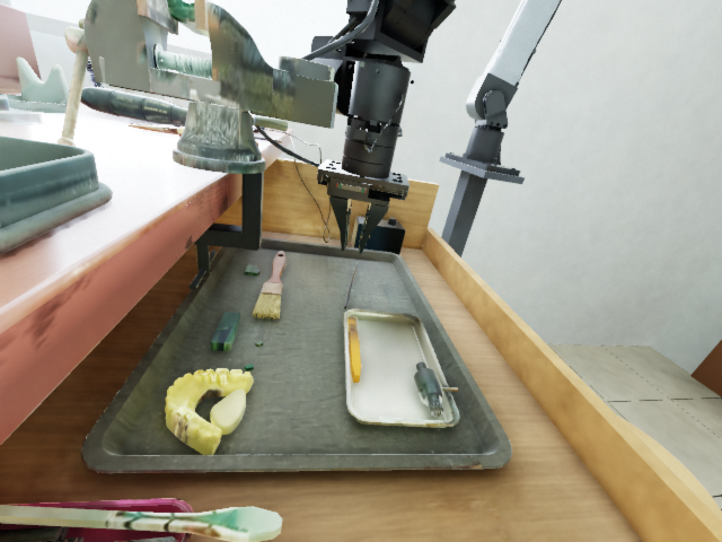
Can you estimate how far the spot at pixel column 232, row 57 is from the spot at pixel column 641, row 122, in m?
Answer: 1.665 metres
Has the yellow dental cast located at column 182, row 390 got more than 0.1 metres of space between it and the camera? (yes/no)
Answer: Yes
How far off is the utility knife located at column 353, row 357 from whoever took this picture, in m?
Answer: 0.293 metres
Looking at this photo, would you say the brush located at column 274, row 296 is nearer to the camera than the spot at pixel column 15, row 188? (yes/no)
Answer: No
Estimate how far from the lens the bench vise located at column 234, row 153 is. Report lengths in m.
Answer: 0.218 metres
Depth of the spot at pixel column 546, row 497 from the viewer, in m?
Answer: 0.219 metres
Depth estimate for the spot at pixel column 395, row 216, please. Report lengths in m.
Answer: 0.597 metres
